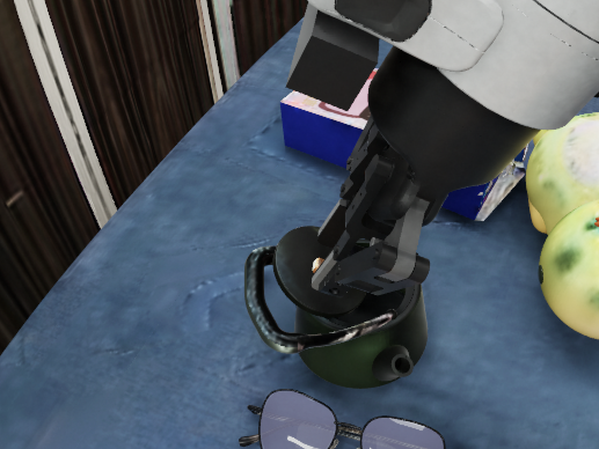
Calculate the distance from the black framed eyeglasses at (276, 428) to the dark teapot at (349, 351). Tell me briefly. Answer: Best guess: 6.8 cm.
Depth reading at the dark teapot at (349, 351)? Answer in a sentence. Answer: It's roughly 36.3 cm from the lens.
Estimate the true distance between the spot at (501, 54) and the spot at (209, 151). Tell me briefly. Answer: Around 42.2 cm, point to point.
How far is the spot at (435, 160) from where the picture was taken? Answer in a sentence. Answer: The spot at (435, 160) sits about 24.3 cm away.
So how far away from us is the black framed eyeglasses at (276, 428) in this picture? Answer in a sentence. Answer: The black framed eyeglasses at (276, 428) sit about 35.8 cm away.
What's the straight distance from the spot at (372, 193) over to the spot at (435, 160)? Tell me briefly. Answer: Approximately 5.0 cm.
